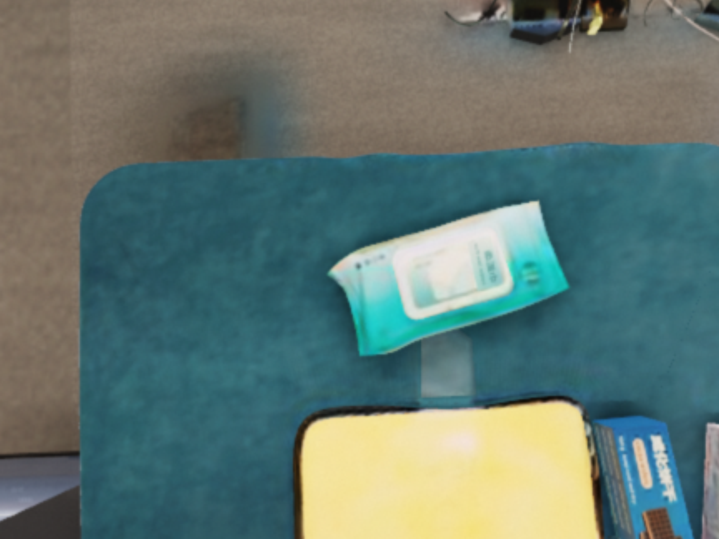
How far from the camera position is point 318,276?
19.33 inches

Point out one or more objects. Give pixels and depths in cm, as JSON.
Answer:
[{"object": "black box", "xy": [530, 19], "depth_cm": 127.9}, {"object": "teal wet wipes pack", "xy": [465, 275], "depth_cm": 43.4}]

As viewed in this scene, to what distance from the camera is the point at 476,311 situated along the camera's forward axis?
43.6 centimetres

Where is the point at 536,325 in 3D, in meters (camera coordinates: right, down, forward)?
(0.179, 0.057, 0.471)

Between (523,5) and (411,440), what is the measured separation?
1235 millimetres

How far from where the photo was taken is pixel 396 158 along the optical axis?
506mm

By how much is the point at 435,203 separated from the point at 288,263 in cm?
16.1

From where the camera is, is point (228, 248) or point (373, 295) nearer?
point (373, 295)

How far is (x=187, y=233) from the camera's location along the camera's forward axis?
1.658 ft

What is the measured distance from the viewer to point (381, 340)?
0.44 m

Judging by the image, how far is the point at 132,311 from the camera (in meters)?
0.49

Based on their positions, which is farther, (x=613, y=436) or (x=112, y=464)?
(x=112, y=464)

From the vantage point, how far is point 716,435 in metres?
0.43

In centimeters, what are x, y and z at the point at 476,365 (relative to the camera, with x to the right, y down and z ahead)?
(11.8, 9.7, 46.8)

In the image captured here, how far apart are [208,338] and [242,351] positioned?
0.119 feet

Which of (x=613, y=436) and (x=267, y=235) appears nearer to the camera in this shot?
(x=613, y=436)

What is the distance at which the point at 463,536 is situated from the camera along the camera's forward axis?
0.44m

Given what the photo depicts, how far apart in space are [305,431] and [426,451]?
122 mm
